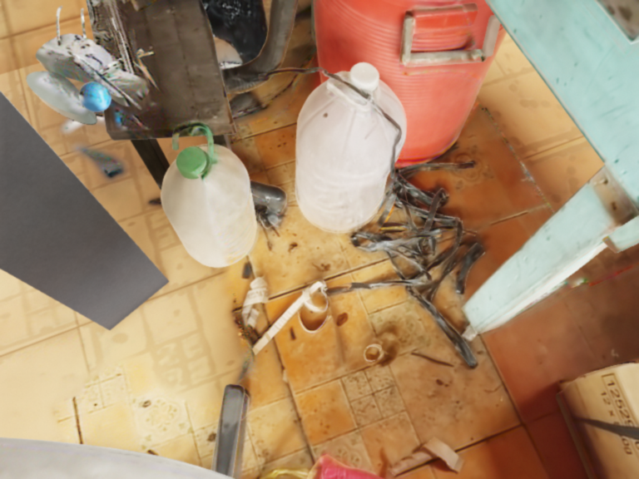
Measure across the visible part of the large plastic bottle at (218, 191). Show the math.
True span ≈ 14.2 cm
Edge pixels: (161, 201), (250, 186)
Apparent span = √((250 - 161)² + (201 - 186)²) = 90 px
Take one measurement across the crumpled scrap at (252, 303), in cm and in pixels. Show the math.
True span ≈ 9.7 cm
Edge pixels: (245, 326), (261, 278)
Apparent span = √((261 - 245)² + (326 - 278)²) = 51 px
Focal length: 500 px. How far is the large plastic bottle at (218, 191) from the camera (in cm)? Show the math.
Depth = focal length × true span / apparent span = 500 × 14.2 / 90 = 78.9 cm
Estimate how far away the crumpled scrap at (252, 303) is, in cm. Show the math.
Depth = focal length × true span / apparent span = 500 × 9.7 / 51 = 95.1 cm
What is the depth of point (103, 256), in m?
0.759
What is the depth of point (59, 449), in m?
0.289
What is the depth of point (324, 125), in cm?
75.2
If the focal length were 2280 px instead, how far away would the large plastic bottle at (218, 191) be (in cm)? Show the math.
Depth = focal length × true span / apparent span = 2280 × 14.2 / 90 = 359.7 cm
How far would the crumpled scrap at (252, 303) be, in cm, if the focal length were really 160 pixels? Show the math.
Depth = focal length × true span / apparent span = 160 × 9.7 / 51 = 30.4 cm
